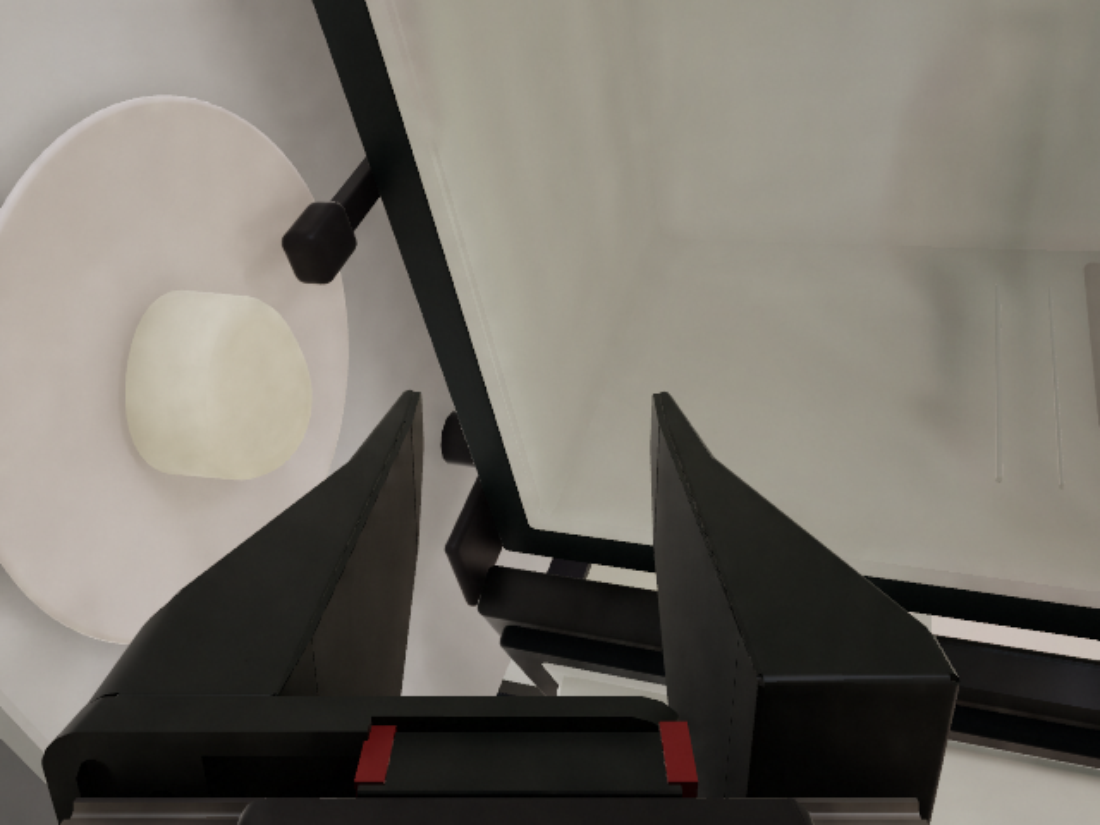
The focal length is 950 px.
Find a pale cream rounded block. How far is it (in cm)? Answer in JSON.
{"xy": [253, 413], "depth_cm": 27.4}
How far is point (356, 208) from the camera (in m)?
0.316
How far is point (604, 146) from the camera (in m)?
0.463
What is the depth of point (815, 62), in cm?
46.8
